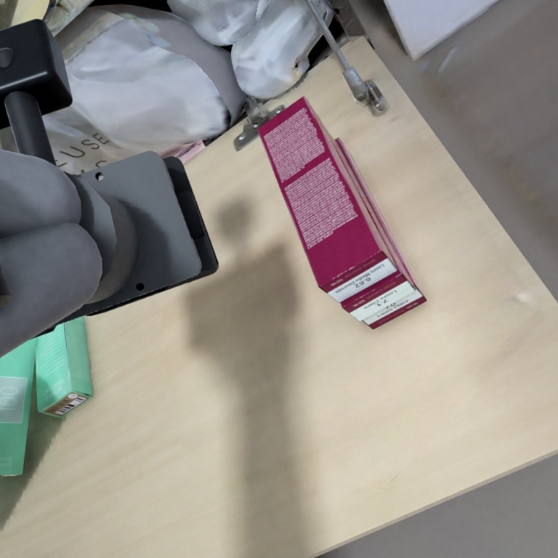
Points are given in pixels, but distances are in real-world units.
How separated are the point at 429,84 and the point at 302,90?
0.439ft

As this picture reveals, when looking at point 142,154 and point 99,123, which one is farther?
point 99,123

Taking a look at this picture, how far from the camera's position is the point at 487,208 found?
0.41 metres

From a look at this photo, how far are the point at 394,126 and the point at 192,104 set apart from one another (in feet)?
0.74

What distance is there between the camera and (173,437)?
472 millimetres

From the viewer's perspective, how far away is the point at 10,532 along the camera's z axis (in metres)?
0.53

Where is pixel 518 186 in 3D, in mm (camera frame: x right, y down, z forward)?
(196, -76, 434)

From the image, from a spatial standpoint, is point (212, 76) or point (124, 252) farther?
point (212, 76)

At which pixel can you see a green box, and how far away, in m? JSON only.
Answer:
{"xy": [55, 353], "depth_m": 0.561}

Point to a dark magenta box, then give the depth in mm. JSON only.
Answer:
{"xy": [309, 195], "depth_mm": 384}

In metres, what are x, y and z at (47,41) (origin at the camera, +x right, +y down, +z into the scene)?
(-0.108, -0.111, 0.248)

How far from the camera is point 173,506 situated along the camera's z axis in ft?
1.45

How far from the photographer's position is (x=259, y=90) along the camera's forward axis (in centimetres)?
59.1

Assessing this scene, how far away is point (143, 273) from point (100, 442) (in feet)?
1.06

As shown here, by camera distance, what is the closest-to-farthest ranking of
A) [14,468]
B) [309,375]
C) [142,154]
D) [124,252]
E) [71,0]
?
1. [124,252]
2. [142,154]
3. [309,375]
4. [71,0]
5. [14,468]

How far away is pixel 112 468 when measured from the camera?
49.4 cm

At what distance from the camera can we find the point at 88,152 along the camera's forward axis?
0.60 m

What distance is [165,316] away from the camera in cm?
54.1

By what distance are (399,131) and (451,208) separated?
4.05 inches
